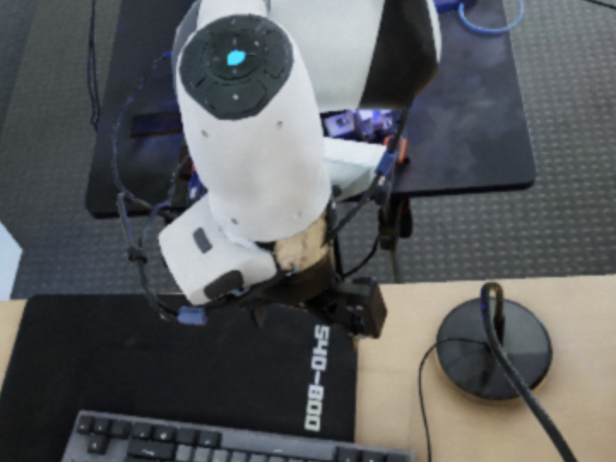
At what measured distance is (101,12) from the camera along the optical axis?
7.923ft

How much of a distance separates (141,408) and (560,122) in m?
1.464

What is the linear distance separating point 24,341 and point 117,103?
1.332 ft

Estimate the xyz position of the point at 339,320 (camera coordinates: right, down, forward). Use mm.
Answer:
(27, 76, 669)

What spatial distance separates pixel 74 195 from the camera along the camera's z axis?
6.639ft

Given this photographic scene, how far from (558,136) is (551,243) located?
0.319m

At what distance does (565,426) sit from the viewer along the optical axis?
0.798 metres

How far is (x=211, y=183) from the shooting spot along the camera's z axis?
500mm

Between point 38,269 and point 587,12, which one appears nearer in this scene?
point 38,269

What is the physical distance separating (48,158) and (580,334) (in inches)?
64.13

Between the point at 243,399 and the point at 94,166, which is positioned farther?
the point at 94,166

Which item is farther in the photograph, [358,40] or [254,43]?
[358,40]

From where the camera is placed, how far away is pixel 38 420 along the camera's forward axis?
859 mm

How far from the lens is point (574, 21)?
216.7cm

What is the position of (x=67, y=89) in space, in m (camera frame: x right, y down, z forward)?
(-0.690, -0.405, 2.244)

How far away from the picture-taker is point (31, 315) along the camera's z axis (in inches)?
36.75

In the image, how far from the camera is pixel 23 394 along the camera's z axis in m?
0.878

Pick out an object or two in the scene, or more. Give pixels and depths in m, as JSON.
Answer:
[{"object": "black desk lamp", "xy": [474, 365], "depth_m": 0.821}]
